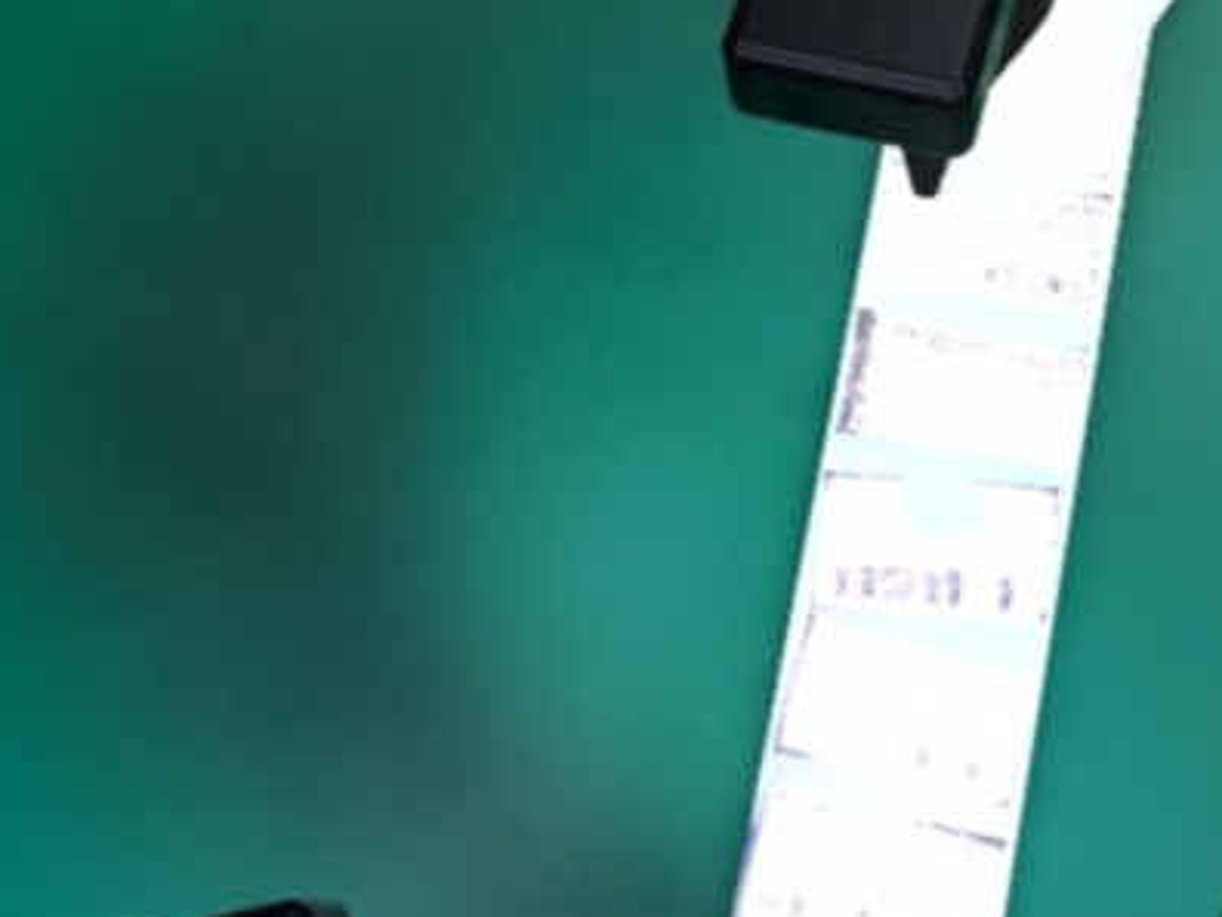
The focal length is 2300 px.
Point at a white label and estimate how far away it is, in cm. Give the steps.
Location: (911, 387)
Edge pixels: (849, 370), (1084, 410)
Apparent size = √((1084 − 849)² + (410 − 370)²) = 238 px
Actual size ≈ 5.9 cm
Distance = focal length × actual size / apparent size = 2300 × 5.9 / 238 = 57.0 cm
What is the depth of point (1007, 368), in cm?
57.5
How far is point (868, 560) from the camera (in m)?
0.564
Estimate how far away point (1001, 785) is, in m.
0.544
